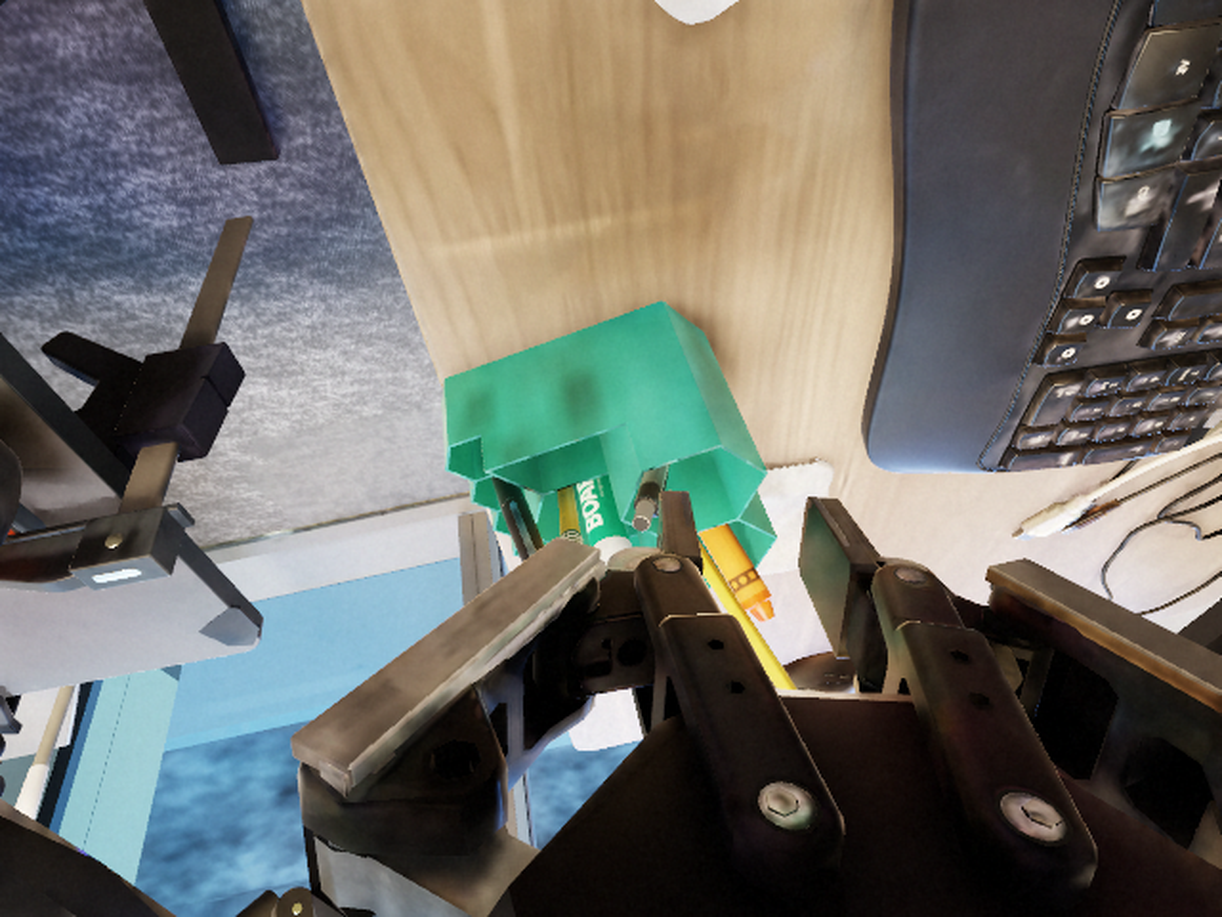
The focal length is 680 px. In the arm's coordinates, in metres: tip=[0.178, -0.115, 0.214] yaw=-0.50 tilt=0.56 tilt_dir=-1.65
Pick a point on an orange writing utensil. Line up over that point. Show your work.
Orange writing utensil: at (722, 553)
Spot straight below the gripper: (620, 218)
Error right in the picture ≈ 0.034 m
Error up in the picture ≈ -0.124 m
Picture right, in the arm's axes = (cos(yaw), sin(yaw)) = (cos(-0.50), sin(-0.50)) = (0.878, -0.479)
Picture up, in the arm's axes = (-sin(yaw), cos(yaw)) = (0.479, 0.878)
Move = error right × picture right + error up × picture up = 0.034 × (0.878, -0.479) + (-0.124) × (0.479, 0.878) = (-0.030, -0.125) m
Goal = tip + move = (0.178, -0.115) + (-0.030, -0.125) = (0.148, -0.240) m
Length of the move = √((-0.030)² + (-0.125)²) = 0.129 m
Lined up to begin with (within 0.02 m)? 0.129 ≥ 0.02, so no
